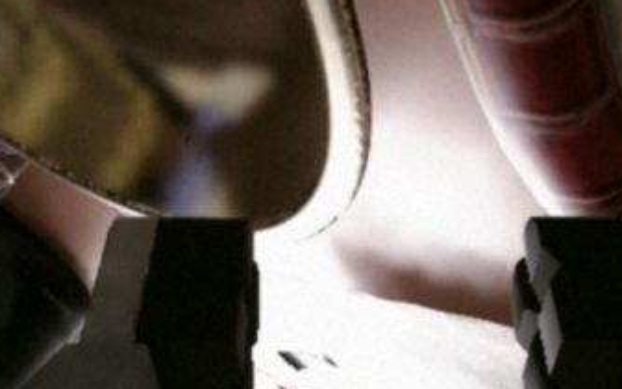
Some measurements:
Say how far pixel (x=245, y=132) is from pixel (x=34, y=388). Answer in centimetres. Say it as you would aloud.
Nine centimetres.
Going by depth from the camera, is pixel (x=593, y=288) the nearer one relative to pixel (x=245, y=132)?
Yes.
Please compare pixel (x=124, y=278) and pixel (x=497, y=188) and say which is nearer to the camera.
Pixel (x=124, y=278).
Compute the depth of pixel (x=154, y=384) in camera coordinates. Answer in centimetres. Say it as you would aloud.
Eight centimetres.
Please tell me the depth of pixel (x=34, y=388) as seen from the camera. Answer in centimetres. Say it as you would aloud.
Seven centimetres.
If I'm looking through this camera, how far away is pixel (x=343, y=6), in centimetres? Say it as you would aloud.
Eight centimetres.
